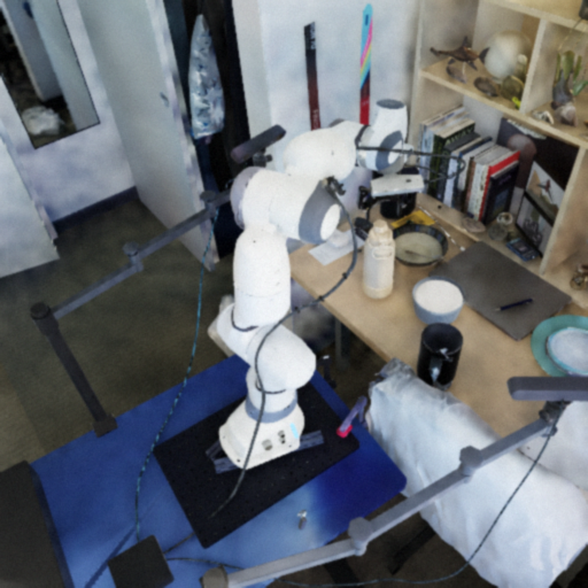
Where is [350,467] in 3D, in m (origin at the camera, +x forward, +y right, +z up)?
(1.433, 0.143, -0.437)

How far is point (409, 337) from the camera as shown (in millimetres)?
1677

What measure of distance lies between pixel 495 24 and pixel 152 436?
63.60 inches

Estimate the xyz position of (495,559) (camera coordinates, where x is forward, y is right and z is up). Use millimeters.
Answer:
(1312, 464, -612)

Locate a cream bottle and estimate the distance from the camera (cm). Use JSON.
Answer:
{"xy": [374, 286], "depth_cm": 174.5}

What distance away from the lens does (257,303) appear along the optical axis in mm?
1091

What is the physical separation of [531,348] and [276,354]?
2.694ft

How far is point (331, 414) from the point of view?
152.8 cm

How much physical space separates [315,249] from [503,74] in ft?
2.58

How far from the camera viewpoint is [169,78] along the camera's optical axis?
227.3 cm

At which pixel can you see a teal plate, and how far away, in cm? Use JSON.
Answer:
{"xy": [547, 327], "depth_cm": 165.5}

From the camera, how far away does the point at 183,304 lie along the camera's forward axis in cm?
288.9

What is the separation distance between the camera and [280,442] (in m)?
1.41

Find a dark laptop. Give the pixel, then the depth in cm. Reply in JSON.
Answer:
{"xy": [473, 272], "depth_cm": 181.7}

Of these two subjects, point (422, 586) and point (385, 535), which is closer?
point (422, 586)

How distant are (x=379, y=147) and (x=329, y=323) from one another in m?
1.32

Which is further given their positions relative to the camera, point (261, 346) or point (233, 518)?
point (233, 518)

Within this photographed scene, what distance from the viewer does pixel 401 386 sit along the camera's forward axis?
138.6cm

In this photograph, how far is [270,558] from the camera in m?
1.30
